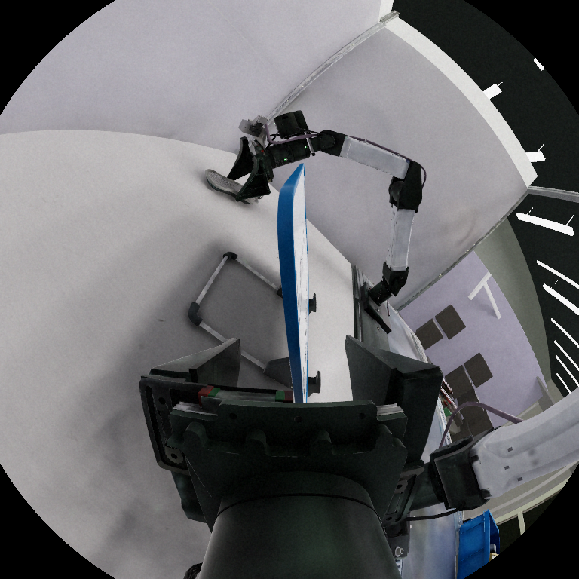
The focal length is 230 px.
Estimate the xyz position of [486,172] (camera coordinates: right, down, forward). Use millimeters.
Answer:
(891, -530, 688)

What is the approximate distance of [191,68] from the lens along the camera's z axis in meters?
0.347

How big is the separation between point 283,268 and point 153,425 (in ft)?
0.282

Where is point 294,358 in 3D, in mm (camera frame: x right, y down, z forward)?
(2, 34, 113)

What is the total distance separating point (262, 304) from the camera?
327 millimetres

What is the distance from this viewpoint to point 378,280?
3.374 ft

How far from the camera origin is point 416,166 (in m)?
0.456

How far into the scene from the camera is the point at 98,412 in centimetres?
10.5

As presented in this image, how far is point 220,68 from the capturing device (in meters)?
0.406

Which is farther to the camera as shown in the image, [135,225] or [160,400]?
[135,225]

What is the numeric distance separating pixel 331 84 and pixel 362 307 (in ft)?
3.071

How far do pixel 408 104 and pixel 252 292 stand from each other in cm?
102.3

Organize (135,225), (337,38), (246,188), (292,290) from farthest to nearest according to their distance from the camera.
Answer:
(337,38)
(246,188)
(135,225)
(292,290)

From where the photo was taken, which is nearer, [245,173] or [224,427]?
[224,427]

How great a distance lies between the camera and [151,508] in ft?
0.274

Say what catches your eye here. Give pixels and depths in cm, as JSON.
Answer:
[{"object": "grey dish sponge", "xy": [212, 176], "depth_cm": 46.5}, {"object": "whiteboard stand", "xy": [198, 320], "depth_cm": 21.6}]

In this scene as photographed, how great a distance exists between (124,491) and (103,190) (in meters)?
0.331

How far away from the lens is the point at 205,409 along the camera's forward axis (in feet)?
0.223
